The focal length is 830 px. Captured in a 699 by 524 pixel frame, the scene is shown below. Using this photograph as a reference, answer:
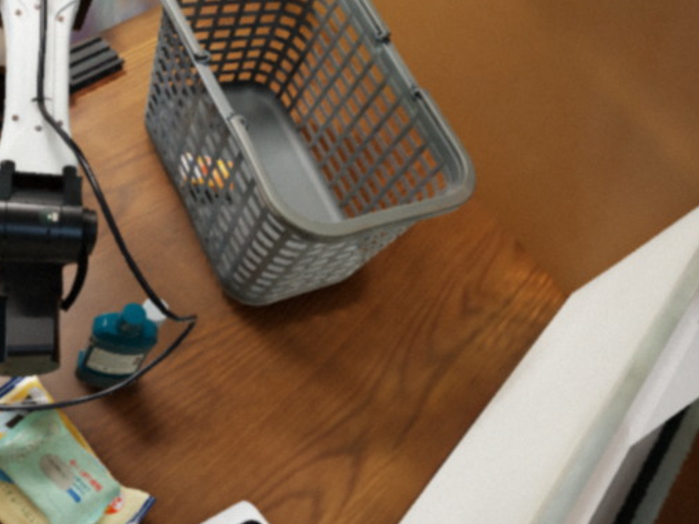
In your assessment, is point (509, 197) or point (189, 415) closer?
point (189, 415)

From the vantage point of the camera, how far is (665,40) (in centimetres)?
110.7

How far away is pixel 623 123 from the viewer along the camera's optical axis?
47.21 inches

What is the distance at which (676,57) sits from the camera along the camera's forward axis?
1108mm

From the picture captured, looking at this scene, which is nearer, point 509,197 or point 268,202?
point 268,202

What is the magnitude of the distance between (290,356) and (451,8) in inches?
23.73

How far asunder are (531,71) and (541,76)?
17 millimetres

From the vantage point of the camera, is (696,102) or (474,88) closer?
(696,102)

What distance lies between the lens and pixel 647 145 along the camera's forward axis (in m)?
1.192

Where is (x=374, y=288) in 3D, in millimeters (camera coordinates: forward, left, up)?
(1234, -36, -40)

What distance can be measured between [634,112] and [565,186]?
17.2 cm

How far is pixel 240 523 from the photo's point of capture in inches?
35.76

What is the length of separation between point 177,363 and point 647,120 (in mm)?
726

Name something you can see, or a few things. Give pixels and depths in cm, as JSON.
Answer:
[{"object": "gray plastic basket", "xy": [257, 259], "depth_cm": 113.5}, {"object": "light teal wipes pack", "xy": [69, 508], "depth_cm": 84.0}, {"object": "teal mouthwash bottle", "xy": [124, 348], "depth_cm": 88.6}]

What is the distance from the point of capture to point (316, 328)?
3.787ft

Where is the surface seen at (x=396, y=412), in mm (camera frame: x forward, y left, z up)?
(1142, -64, -206)

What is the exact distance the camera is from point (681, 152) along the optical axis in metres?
1.164

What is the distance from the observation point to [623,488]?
730 millimetres
